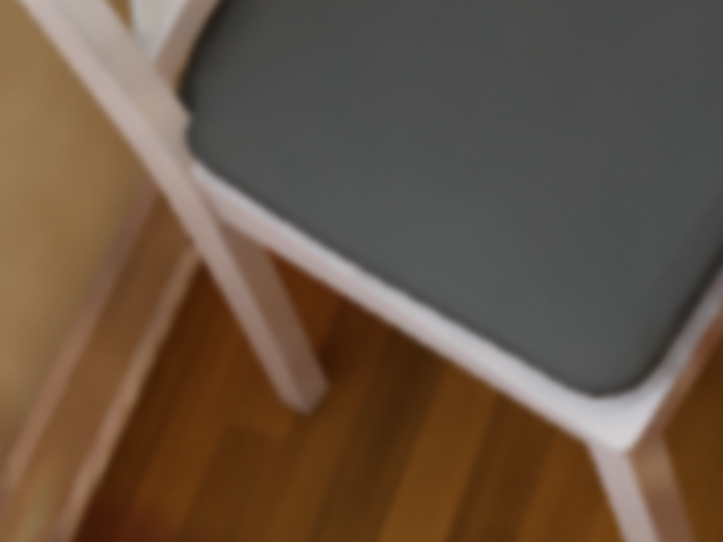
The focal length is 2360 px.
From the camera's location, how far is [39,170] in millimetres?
1935

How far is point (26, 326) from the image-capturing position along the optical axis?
6.492 ft

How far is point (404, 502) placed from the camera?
2.04 m

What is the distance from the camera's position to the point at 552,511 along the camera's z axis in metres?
2.00

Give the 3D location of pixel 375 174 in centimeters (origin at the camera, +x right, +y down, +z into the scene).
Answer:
(1.0, -6.6, 161.2)

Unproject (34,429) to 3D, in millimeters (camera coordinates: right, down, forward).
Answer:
(-271, 131, 2013)

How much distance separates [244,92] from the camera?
1.67m

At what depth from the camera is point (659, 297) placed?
5.013ft

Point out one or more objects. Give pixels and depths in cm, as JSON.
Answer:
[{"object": "chair", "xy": [515, 14], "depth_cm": 164.4}]

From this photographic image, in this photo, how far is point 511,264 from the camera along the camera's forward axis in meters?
1.56

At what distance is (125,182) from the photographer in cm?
207.7

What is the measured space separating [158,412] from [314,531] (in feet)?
0.63
